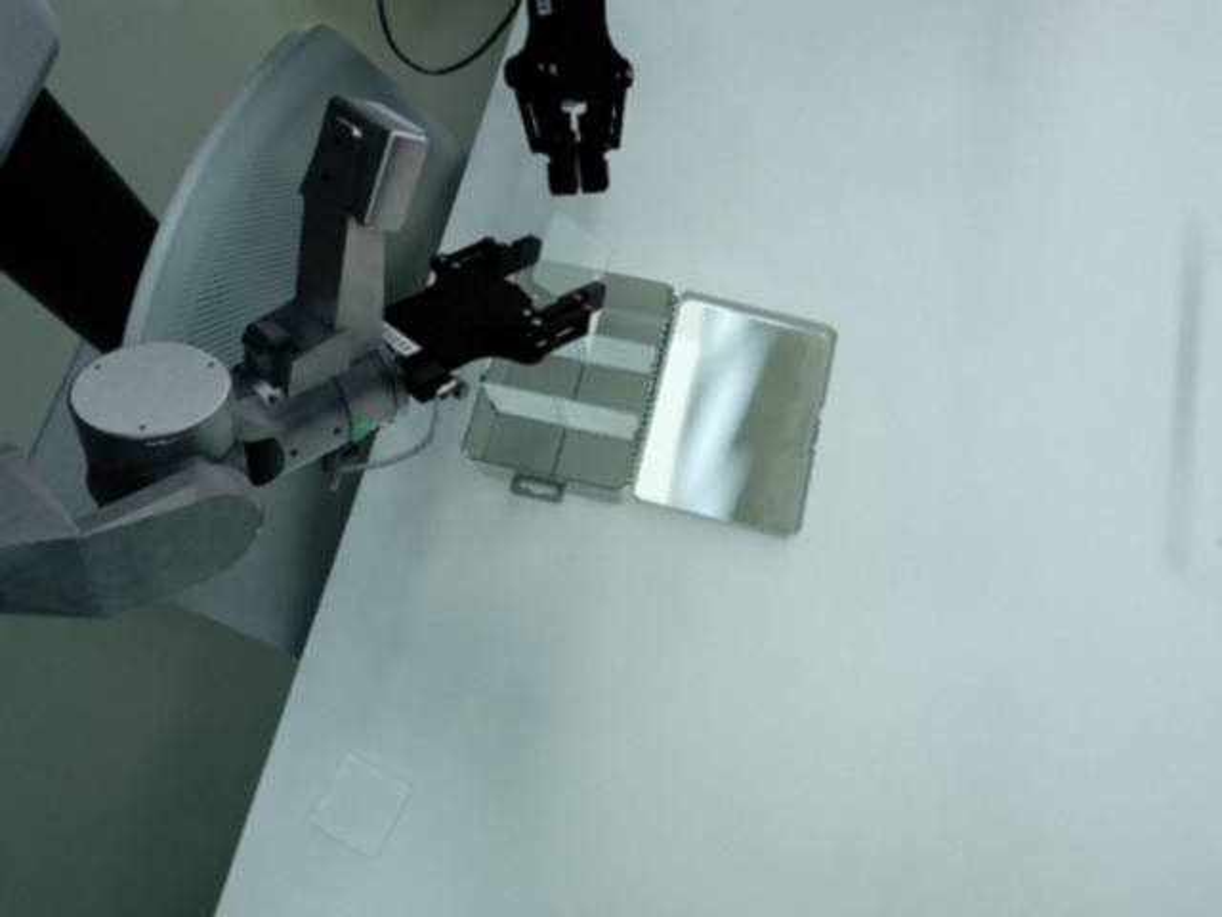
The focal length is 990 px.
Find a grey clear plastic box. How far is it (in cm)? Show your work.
Pixel: (753, 421)
Edge pixels: (481, 368), (819, 433)
Span in pixels = √((819 - 481)² + (433 - 368)²) = 344 px
Physical span ≈ 24.4 cm
Distance = focal length · physical span / span in pixels = 990 · 24.4 / 344 = 70.2 cm
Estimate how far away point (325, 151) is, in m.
0.445
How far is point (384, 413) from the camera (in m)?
0.519
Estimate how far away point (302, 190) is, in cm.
45.7
